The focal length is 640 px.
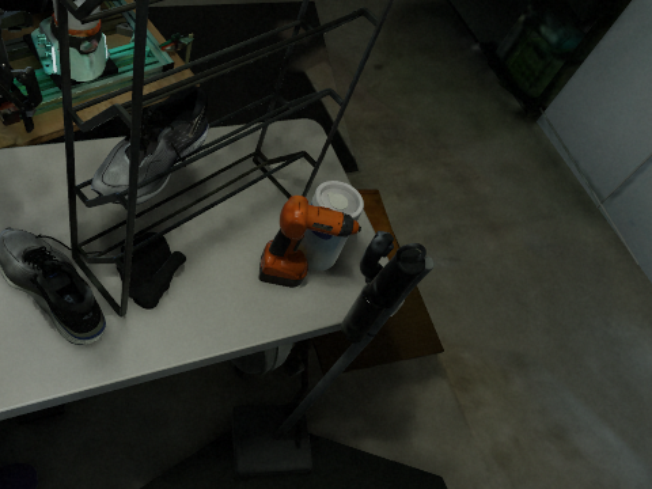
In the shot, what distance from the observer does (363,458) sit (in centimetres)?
216.8

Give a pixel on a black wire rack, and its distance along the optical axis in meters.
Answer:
[65,6], 0.812 meters

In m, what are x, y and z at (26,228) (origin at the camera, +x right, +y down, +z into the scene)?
(-0.636, -0.033, 1.339)

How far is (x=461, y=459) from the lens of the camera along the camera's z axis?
228.2cm

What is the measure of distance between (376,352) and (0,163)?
1230 millimetres

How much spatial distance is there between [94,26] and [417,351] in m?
1.37

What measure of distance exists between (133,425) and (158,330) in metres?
0.86

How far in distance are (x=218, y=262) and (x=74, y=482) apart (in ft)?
3.12

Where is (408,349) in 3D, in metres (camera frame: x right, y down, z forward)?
(0.272, 0.348, 2.106)

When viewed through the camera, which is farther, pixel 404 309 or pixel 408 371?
pixel 408 371

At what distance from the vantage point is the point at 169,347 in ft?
4.24

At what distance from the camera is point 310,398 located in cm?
176.7

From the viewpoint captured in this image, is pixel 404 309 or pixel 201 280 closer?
pixel 201 280

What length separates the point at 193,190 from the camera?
1.52m

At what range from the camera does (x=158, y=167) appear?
3.778ft

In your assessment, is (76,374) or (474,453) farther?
(474,453)

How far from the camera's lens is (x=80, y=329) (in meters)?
1.20

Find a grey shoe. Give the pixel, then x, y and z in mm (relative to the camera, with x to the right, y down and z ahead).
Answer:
(22, 262), at (-591, 36, 1225)

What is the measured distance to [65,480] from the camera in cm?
187.6
